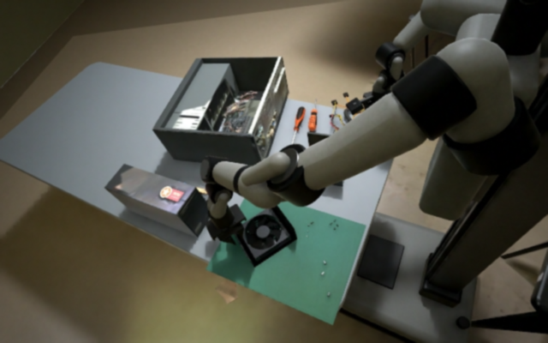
Between the dark grey box located at 175,199 and the open grey computer case located at 219,91, the distance is 49 cm.
Looking through the camera, the tan cardboard sheet located at 228,285 is about 91 cm away.
The segment joining the black computer component located at 257,249 and the tan cardboard sheet located at 228,285 has a length of 14 cm.
The vector from the spot at 322,264 to the spot at 66,128 has a length of 135 cm.
Relative to the camera, the open grey computer case located at 219,91 sits at a depth of 117 cm.
Relative to the camera, the black computer component located at 257,249 sits at a depth of 90 cm.
Judging by eye, the spot at 308,115 is 120 cm from the camera.
